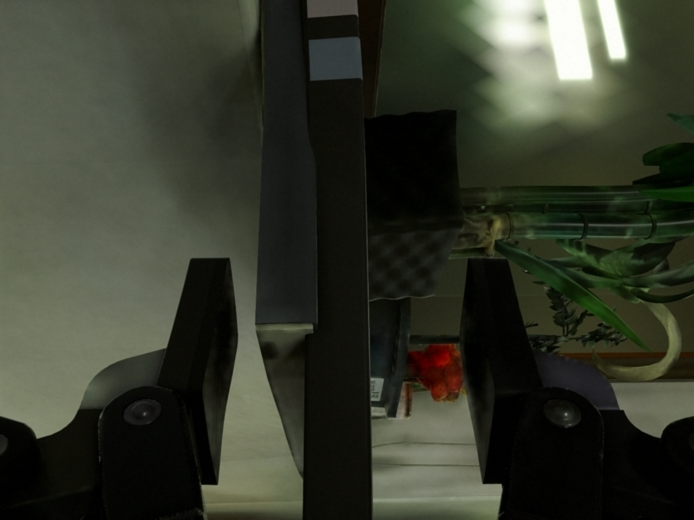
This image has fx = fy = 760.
would 30 centimetres of forward travel leave the gripper short of the bamboo plant at (404, 193)
No.
would 1 centimetre of forward travel leave the gripper short of pixel (170, 51)
Yes.
would 30 centimetres of forward travel leave the gripper short of pixel (569, 232)
No.
would 10 centimetres of forward travel leave the gripper short of pixel (63, 235)
No.
For this frame, decide whether the end effector is aligned with the bamboo plant at (404, 193) to within 5.1 centimetres.
No.
